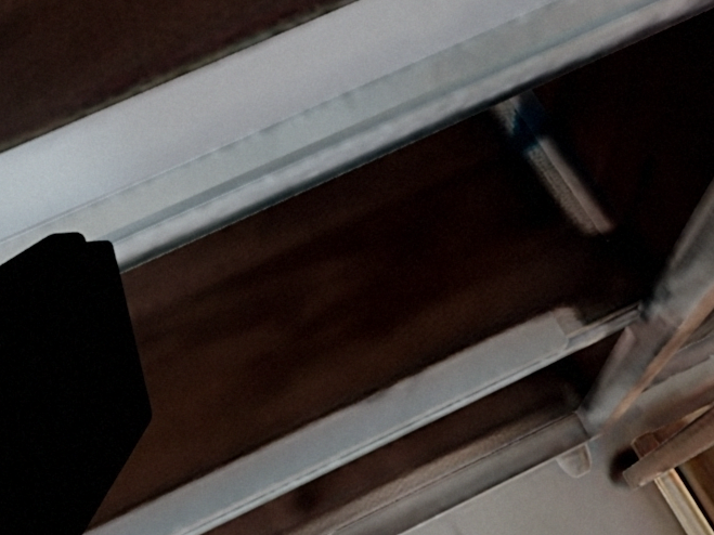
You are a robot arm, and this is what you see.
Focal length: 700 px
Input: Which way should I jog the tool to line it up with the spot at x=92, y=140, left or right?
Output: That's left.
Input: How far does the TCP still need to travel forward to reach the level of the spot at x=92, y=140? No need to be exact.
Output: 3in ahead.
